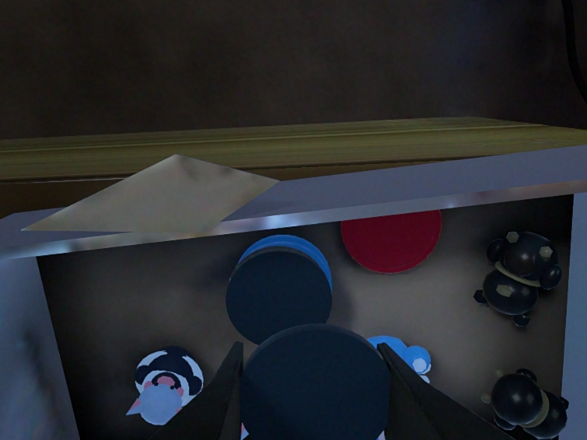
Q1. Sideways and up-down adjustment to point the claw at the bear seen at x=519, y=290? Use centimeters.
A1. 9.6 cm to the right; 1.5 cm up

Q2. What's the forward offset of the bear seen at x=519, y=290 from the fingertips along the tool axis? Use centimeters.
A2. 5.3 cm

